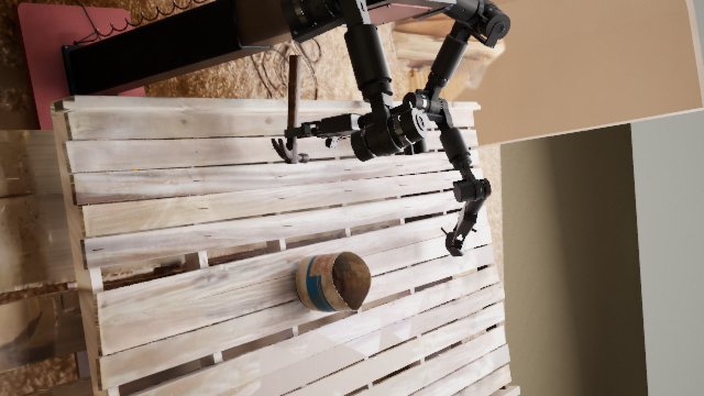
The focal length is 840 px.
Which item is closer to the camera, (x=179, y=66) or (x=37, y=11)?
(x=179, y=66)

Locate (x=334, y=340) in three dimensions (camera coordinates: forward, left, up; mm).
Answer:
(2502, 51, -422)

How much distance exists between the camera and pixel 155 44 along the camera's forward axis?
258.2 cm

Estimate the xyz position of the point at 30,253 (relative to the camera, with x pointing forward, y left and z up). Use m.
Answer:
(1.818, 0.693, -0.120)

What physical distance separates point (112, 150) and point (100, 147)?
0.110ft

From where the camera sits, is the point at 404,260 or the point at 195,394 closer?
the point at 195,394

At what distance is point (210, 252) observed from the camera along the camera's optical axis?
2270mm

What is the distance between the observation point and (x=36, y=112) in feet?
8.84

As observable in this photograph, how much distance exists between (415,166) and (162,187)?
1.22 m

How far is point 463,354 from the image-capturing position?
314.7cm

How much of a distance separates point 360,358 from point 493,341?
3.100 ft

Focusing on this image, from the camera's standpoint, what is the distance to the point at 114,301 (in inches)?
73.09

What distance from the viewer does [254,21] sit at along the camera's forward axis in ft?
7.78

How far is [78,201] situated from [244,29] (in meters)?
0.81

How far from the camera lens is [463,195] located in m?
2.55

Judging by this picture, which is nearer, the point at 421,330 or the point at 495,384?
the point at 421,330

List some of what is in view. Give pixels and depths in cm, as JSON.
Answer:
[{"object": "pale wooden plank", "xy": [217, 210], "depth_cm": 215.3}]

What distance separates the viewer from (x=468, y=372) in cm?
315.2
